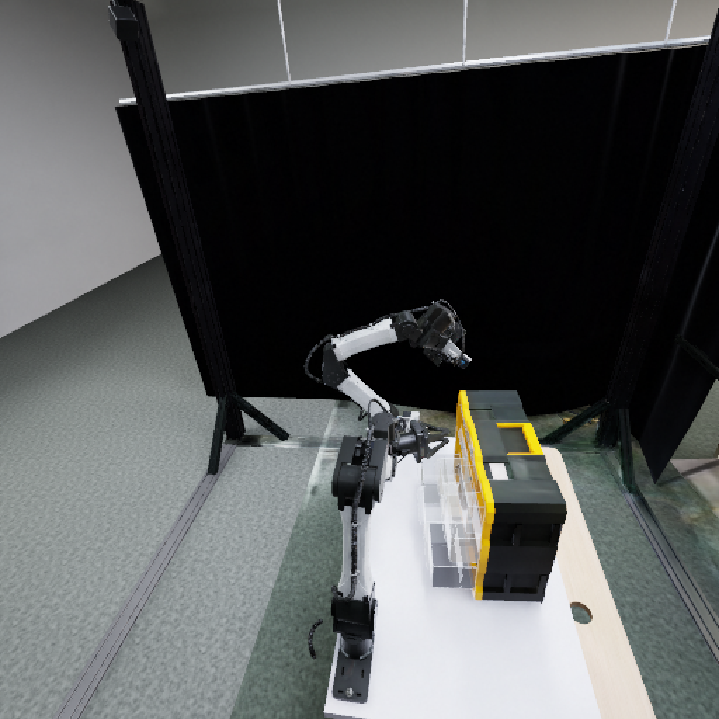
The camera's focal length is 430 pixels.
farther from camera: the surface at (559, 393) or the surface at (465, 143)? the surface at (559, 393)
Please compare the surface at (355, 517) and the surface at (483, 433) and say which is nearer to the camera. the surface at (355, 517)
From where this photo was taken, how far away is the surface at (517, 287) (cm)? Round it. ~209 cm
Given the surface at (339, 177) and the surface at (486, 697), return the one closer to the camera. the surface at (486, 697)
